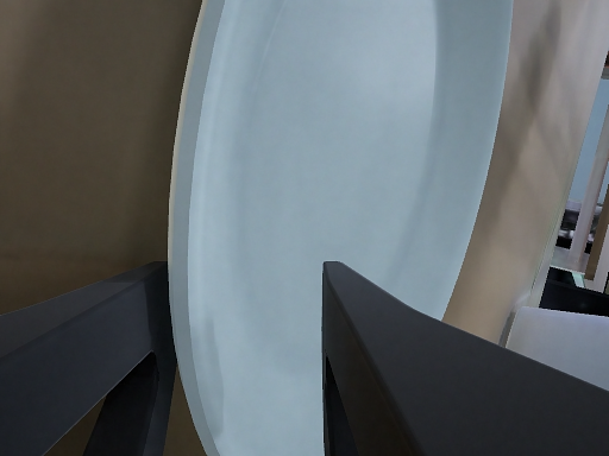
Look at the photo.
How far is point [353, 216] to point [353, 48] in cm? 4.0 cm
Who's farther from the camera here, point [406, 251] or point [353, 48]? Point [406, 251]
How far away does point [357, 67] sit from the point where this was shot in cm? 13.4 cm
